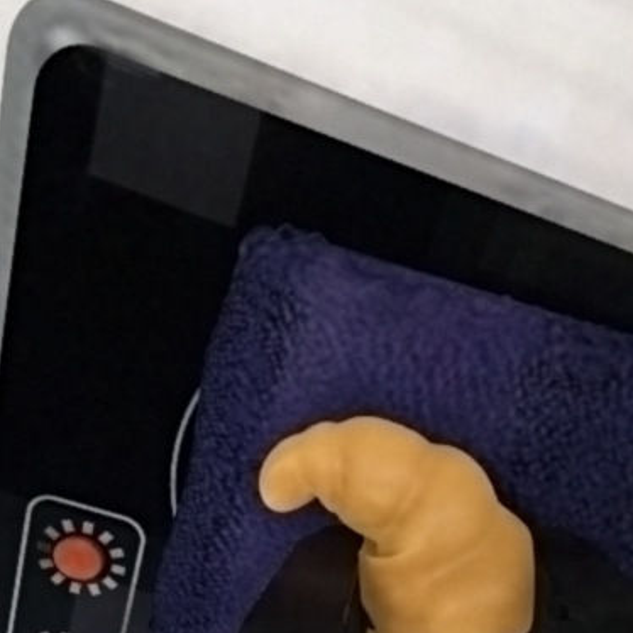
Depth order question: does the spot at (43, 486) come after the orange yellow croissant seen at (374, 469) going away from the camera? Yes
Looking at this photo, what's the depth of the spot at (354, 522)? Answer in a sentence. The estimated depth of the spot at (354, 522) from the camera is 0.091 meters.
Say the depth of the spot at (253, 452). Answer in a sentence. In camera coordinates, the spot at (253, 452) has a depth of 0.117 meters.
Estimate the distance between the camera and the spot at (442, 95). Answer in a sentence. The estimated depth of the spot at (442, 95) from the camera is 0.123 meters.
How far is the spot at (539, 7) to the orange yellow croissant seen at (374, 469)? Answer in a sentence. The distance of the spot at (539, 7) from the orange yellow croissant seen at (374, 469) is about 0.095 meters.
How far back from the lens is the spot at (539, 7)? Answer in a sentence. The distance from the camera to the spot at (539, 7) comes out to 0.118 meters.
